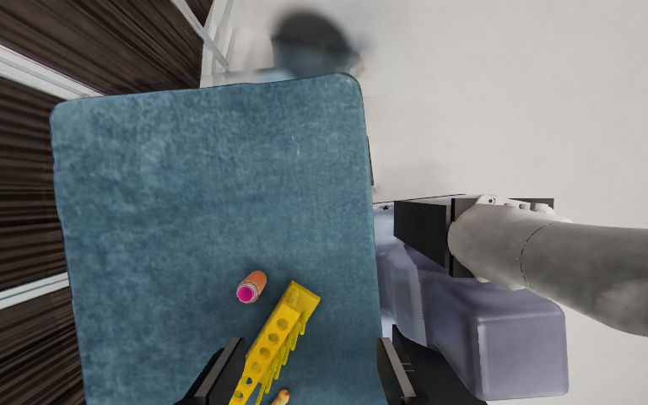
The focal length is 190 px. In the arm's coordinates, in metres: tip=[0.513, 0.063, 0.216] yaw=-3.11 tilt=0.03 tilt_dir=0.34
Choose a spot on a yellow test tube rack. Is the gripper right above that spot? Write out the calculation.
Yellow test tube rack: at (264, 346)
Spot straight below the gripper: (323, 238)
Offset right in the image: about -0.104 m
Offset up in the image: about -0.176 m
Image right, in the arm's axes = (cos(yaw), sin(yaw)) = (cos(-3.11), sin(-3.11)) = (-1.000, -0.032)
Image up, in the arm's axes = (-sin(yaw), cos(yaw)) = (0.032, -1.000)
Move = offset right * image right + offset up * image up = -0.104 * (-1.000, -0.032) + (-0.176) * (0.032, -1.000) = (0.098, 0.179) m
Target = tip + move = (0.513, 0.063) + (0.098, 0.179) = (0.611, 0.242) m
Length of the move = sqrt(0.098^2 + 0.179^2) = 0.204 m
Lined up (within 0.02 m)? 0.204 >= 0.02, so no
